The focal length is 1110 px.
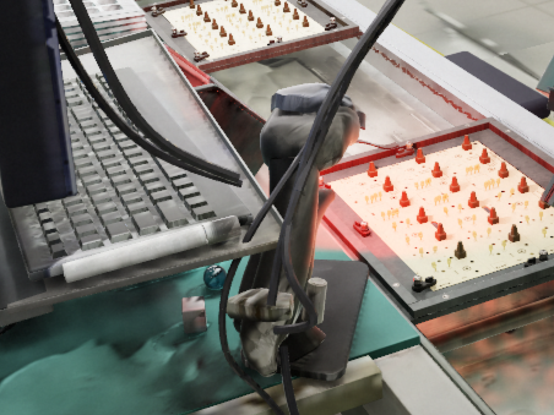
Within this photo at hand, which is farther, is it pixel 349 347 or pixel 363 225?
pixel 363 225

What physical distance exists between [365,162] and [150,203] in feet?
1.38

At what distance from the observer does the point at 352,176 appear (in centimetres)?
109.9

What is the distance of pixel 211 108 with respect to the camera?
3.358ft

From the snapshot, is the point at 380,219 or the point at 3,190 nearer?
the point at 3,190

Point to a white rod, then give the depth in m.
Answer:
[194,240], 0.694 m

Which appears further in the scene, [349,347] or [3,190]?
[349,347]

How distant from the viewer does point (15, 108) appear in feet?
1.98

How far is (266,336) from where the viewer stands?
75.8 cm

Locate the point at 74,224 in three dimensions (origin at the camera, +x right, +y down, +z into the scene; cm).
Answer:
(-13.1, 1.1, 71.4)

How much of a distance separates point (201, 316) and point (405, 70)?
572 mm

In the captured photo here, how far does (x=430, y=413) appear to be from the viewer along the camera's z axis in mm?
786

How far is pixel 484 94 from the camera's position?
4.042ft

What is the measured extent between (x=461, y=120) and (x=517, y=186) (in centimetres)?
21.9

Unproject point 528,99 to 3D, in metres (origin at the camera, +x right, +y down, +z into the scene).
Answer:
(0.423, -0.182, 1.881)

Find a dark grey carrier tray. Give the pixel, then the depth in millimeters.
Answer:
[352, 233], 992 millimeters

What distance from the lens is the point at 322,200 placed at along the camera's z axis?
33.24 inches

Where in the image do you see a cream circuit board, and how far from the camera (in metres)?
[512,200], 1.029 metres

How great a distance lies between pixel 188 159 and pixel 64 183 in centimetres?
7.3

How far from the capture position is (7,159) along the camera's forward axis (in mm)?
616
